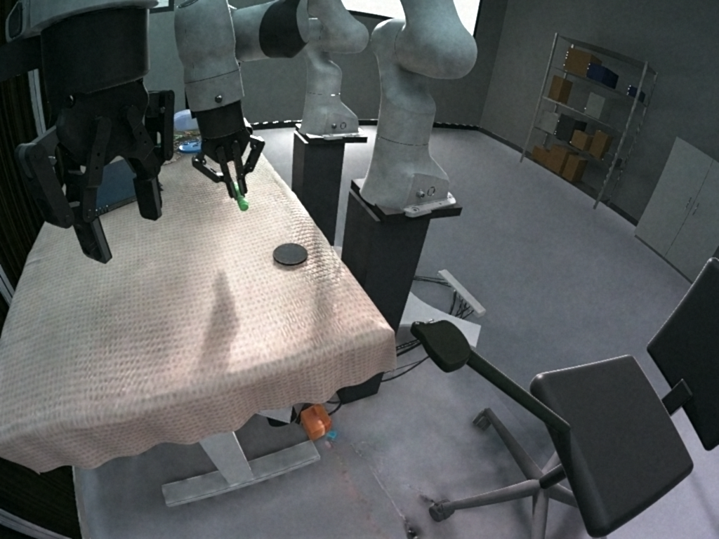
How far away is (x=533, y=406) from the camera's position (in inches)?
23.43

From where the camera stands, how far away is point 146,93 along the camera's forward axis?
0.190 metres

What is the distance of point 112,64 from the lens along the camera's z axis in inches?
5.14

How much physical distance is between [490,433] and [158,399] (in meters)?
1.151

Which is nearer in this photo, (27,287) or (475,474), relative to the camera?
(27,287)

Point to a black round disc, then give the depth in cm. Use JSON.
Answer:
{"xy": [290, 255], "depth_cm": 54.4}

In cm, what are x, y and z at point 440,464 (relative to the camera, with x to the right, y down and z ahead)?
(27.3, 65.6, 99.2)

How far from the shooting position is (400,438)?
106.1cm

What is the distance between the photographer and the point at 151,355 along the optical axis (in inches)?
14.14

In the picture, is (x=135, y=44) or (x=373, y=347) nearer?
(x=135, y=44)

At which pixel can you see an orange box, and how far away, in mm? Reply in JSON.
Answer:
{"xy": [312, 424], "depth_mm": 1007}

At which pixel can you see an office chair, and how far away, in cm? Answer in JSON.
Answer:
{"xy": [639, 436], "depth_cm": 56.0}

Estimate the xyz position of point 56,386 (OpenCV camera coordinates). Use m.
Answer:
(-0.377, 0.146, 0.285)

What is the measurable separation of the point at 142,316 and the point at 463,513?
1053 millimetres

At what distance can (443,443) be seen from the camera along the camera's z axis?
3.461 feet

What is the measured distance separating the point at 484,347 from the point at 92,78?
1559mm

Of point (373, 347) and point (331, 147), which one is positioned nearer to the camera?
point (373, 347)

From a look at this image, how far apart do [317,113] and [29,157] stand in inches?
38.43

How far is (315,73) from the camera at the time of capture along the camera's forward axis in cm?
91.5

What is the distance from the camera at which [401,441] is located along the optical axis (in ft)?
3.449
